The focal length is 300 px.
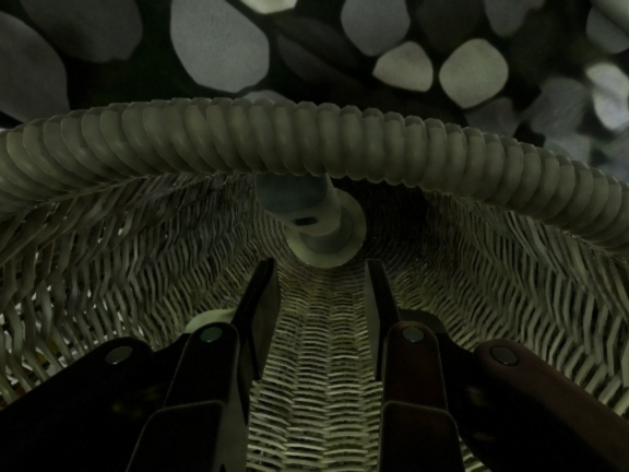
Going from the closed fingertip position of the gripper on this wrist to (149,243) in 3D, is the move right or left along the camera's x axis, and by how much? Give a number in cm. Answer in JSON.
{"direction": "left", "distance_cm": 9.9}

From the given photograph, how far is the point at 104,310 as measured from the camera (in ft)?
0.560

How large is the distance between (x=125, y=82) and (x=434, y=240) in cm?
32.5

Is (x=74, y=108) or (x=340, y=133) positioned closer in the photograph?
(x=340, y=133)

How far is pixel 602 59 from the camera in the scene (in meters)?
0.238

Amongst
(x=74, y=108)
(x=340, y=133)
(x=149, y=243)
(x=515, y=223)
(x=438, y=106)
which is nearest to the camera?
(x=340, y=133)

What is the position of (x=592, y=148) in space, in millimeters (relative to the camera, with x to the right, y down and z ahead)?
(280, -89, 282)

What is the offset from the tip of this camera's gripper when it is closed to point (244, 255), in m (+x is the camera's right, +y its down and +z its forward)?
(-0.077, 0.002, 0.213)

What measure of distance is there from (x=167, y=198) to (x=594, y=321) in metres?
0.213

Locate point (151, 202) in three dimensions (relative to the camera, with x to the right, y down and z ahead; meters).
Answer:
(-0.079, -0.017, 0.155)

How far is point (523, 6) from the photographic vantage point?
236mm

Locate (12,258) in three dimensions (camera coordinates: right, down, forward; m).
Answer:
(-0.092, 0.007, 0.100)

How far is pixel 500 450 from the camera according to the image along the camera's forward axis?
2.57 inches

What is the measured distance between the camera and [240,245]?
1.079 ft

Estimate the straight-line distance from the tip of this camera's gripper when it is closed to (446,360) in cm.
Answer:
5.7

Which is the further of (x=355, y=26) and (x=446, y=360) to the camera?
(x=355, y=26)

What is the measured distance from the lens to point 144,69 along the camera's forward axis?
0.278 metres

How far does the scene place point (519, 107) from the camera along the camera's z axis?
0.268 meters

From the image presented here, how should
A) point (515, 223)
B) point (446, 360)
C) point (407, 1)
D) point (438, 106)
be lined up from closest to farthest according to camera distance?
1. point (446, 360)
2. point (515, 223)
3. point (407, 1)
4. point (438, 106)

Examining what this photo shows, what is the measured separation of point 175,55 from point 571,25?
33.4 centimetres

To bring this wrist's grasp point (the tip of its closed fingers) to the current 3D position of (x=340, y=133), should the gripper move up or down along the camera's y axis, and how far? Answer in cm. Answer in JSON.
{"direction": "up", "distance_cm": 3.3}

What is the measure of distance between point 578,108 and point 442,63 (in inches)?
5.29

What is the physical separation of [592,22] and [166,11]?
34.8cm

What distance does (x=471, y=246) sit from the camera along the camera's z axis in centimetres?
23.5

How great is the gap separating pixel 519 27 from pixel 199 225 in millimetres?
314

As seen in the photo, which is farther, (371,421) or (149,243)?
(371,421)

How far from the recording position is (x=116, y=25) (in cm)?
26.6
